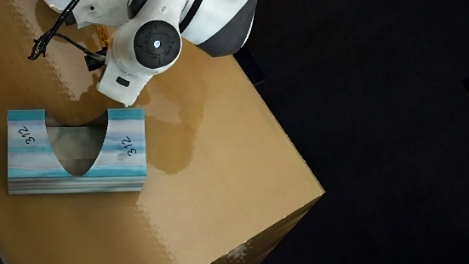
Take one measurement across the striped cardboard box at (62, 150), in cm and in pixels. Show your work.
True size ≈ 22.5 cm
Endpoints: (7, 152), (145, 149)
Size in pixels = sqrt((145 - 7)^2 + (152 - 149)^2) = 138 px
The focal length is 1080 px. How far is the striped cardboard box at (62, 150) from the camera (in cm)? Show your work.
Distance = focal length * true size / size in pixels = 1080 * 22.5 / 138 = 176.1 cm
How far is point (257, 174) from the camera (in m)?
1.908
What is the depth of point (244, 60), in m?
2.784
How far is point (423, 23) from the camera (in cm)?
298.9
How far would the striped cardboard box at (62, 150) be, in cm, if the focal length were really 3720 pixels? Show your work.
Distance = focal length * true size / size in pixels = 3720 * 22.5 / 138 = 606.5 cm
